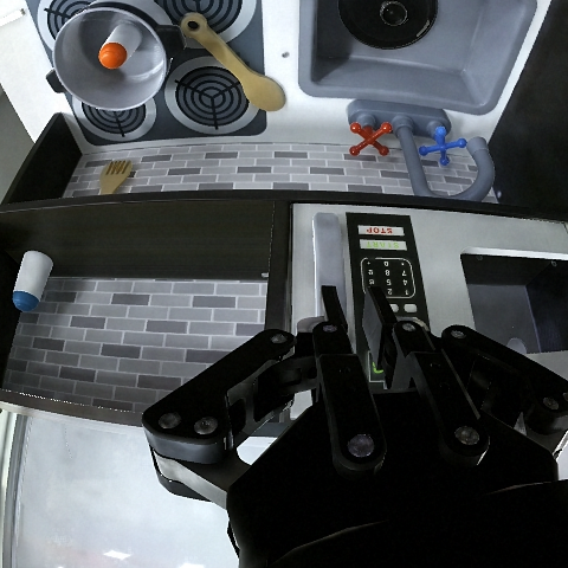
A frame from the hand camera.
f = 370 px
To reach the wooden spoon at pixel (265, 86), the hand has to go left.
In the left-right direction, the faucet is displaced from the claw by 6 inches right.
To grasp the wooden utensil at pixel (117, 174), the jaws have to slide left.
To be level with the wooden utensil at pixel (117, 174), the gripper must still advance 12 inches.
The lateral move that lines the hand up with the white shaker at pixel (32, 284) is 11 inches left.
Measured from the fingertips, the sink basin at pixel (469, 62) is 17 inches away.
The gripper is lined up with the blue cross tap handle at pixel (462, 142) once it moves 7 inches right and 3 inches up.
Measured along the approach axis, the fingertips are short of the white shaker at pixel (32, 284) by 5 inches.
